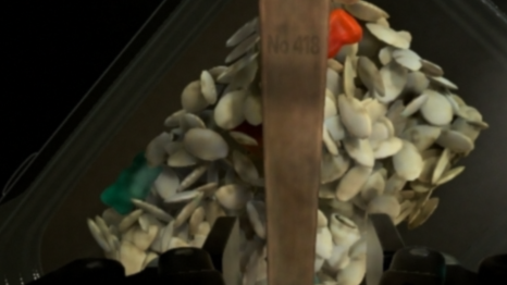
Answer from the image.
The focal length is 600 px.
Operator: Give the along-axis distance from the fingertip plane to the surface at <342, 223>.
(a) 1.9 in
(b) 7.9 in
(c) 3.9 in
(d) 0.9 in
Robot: (a)
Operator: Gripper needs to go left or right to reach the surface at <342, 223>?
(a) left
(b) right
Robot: (b)
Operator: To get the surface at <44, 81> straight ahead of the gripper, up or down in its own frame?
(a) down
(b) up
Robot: (b)
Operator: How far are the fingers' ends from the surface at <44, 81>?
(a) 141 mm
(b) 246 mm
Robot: (a)
